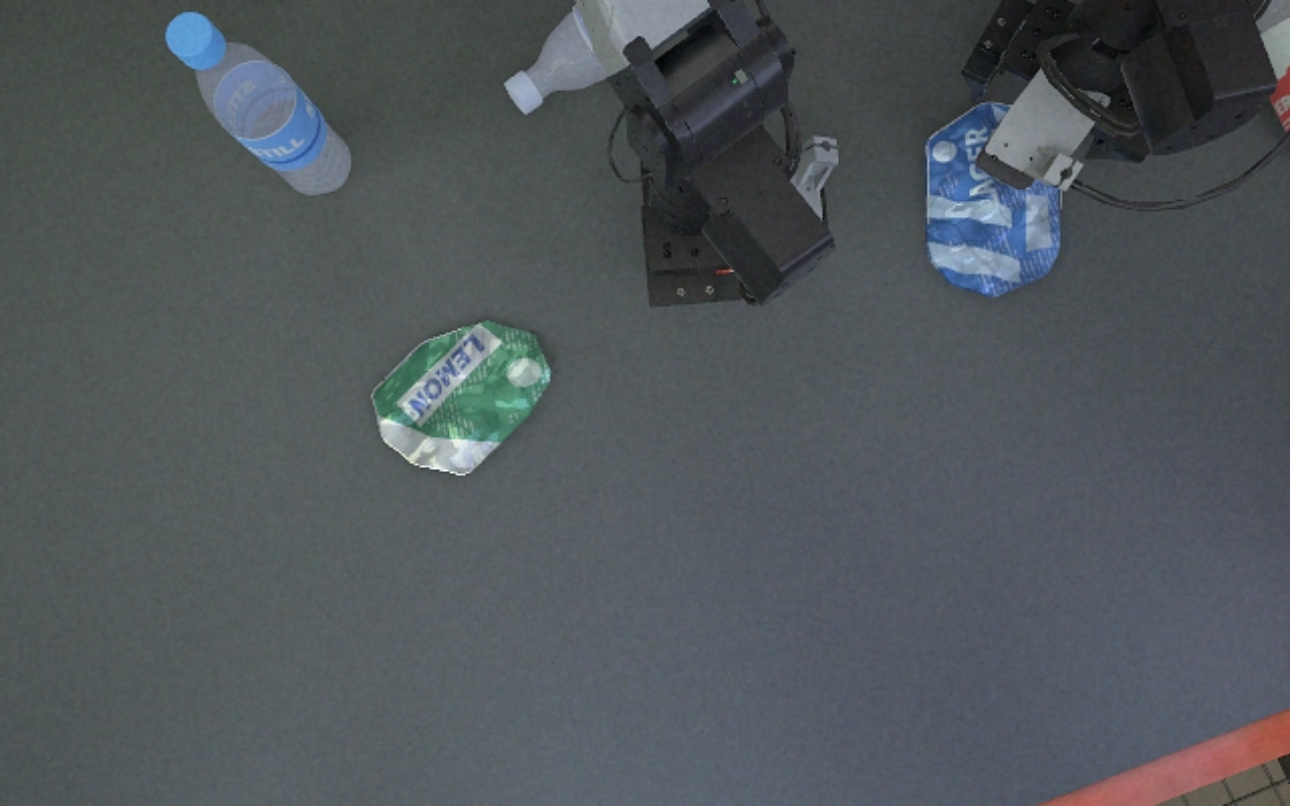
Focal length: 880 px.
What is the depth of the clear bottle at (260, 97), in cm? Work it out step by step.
Actual size: about 5.8 cm
Edges: (227, 131), (285, 73)
Apparent size = sqrt((285 - 227)^2 + (131 - 73)^2) = 82 px
Depth = focal length * actual size / apparent size = 880 * 5.8 / 82 = 62.2 cm
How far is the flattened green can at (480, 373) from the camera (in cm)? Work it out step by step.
Actual size: about 14.0 cm
Edges: (401, 453), (523, 330)
Apparent size = sqrt((523 - 401)^2 + (453 - 330)^2) = 173 px
Depth = focal length * actual size / apparent size = 880 * 14.0 / 173 = 71.2 cm
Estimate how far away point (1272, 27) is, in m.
0.69
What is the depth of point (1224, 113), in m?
0.50
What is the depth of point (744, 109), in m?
0.44
